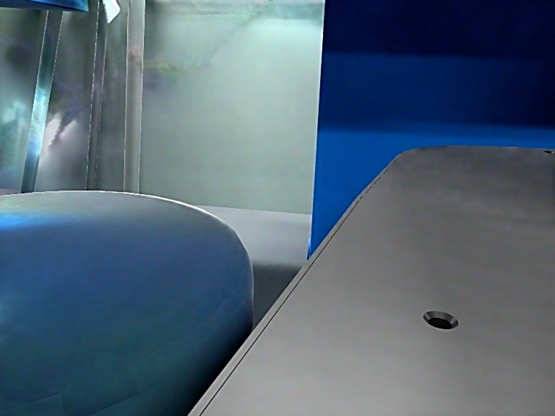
Which has the larger distance to the camera, pixel (185, 410) or pixel (392, 231)? Return JSON.
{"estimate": "pixel (392, 231)"}
Which is further off, pixel (350, 139) or pixel (425, 376)? Return JSON.
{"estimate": "pixel (350, 139)"}
I'm wondering how far pixel (109, 48) is from pixel (185, 410). [mm] Return JSON.
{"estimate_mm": 1480}
Which lies at the greater depth: pixel (109, 48) or pixel (236, 308)? Return JSON.
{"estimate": "pixel (109, 48)"}
Is pixel (368, 352) less than 100 mm away from where the picture was taken? Return JSON.
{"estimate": false}
